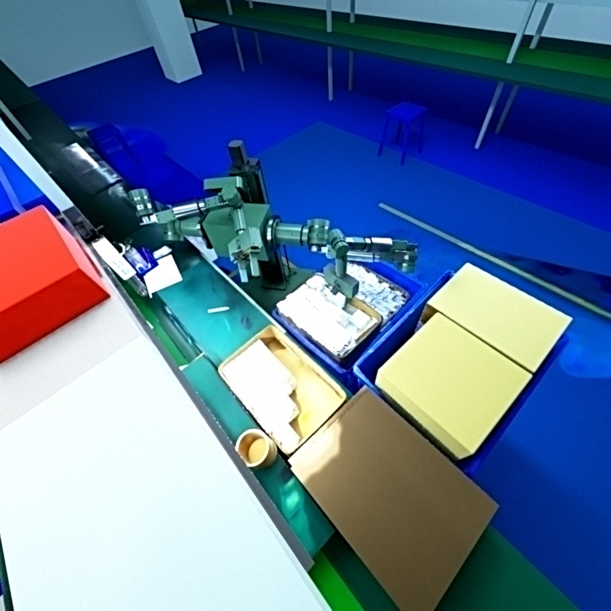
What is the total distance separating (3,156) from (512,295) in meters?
2.060

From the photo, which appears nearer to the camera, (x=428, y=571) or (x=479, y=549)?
(x=428, y=571)

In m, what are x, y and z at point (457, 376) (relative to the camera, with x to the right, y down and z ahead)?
(0.419, 0.196, 0.801)

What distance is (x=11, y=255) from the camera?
746 millimetres

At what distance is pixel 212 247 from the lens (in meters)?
1.436

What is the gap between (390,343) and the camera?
1.076 metres

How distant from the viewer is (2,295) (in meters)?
0.665

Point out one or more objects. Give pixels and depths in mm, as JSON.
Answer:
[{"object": "pale yellow box", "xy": [515, 337], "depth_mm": 849}]

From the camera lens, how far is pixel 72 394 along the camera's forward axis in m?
0.648

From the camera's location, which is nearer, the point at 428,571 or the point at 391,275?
the point at 428,571

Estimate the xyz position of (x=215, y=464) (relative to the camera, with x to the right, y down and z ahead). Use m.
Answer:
(-0.167, 0.294, 0.539)

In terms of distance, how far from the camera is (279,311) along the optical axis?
4.147ft

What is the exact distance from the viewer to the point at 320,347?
117.1 cm

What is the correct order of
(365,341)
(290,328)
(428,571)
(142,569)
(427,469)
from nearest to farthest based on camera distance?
(142,569) < (428,571) < (427,469) < (365,341) < (290,328)

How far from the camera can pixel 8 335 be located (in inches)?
26.80

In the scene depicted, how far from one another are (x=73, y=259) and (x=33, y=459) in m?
0.441

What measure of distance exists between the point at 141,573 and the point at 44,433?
353mm

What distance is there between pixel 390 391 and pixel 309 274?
124.7 cm
